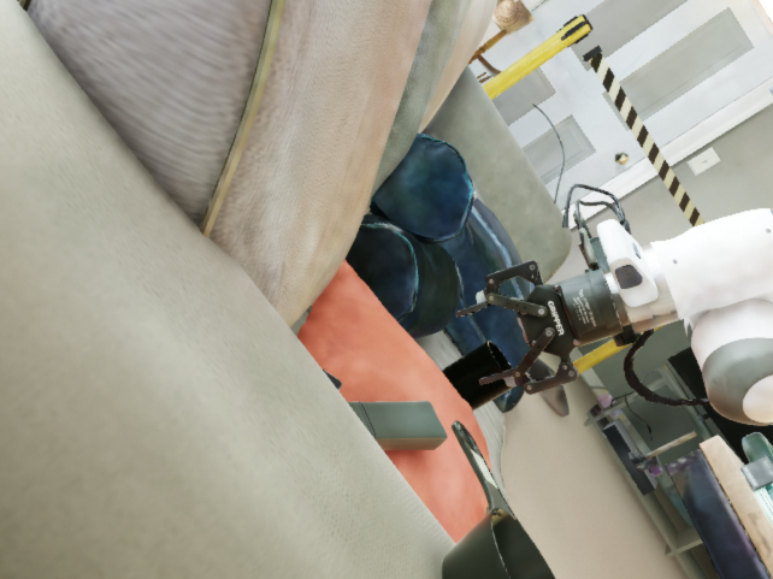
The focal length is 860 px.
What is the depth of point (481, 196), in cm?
217.6
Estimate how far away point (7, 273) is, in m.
0.35
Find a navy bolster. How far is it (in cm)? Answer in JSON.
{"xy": [426, 207], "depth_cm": 122.4}
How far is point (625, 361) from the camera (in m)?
0.98
